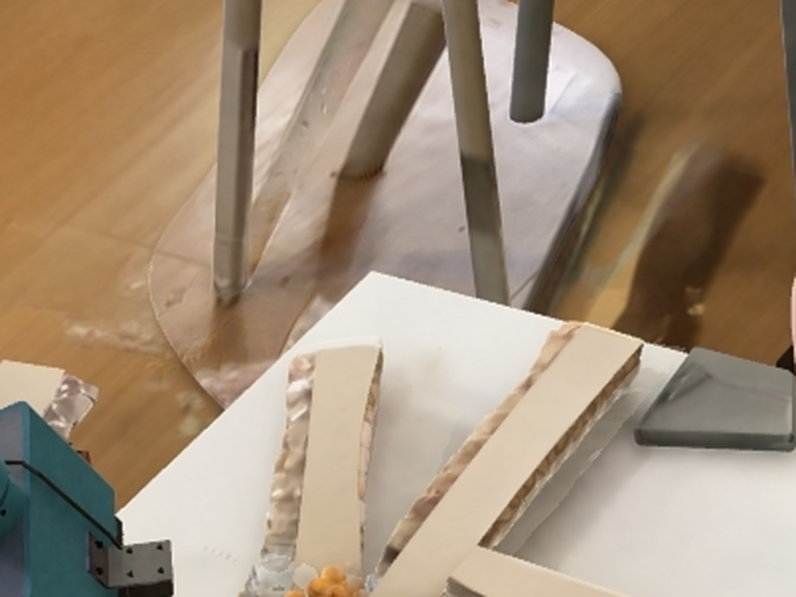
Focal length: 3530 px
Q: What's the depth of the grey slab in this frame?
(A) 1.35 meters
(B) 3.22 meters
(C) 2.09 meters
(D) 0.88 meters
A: (C) 2.09 meters
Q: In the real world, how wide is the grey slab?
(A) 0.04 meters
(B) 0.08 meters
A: (B) 0.08 meters
